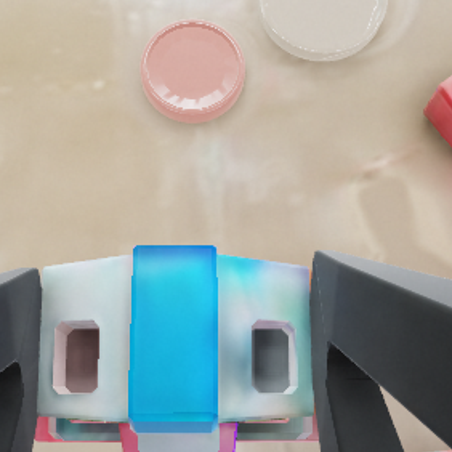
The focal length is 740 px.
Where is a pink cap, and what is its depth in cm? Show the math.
Position in the image: (194, 85)
Edge pixels: (139, 71), (244, 71)
Span in the image = 244 − 139 = 105 px
Physical span ≈ 3.2 cm
Depth = focal length × physical span ÷ span in the image = 740 × 3.2 ÷ 105 = 22.6 cm
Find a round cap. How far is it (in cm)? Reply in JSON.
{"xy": [343, 0], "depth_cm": 23.5}
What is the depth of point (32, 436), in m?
0.096
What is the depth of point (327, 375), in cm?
8.8
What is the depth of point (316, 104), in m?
0.230
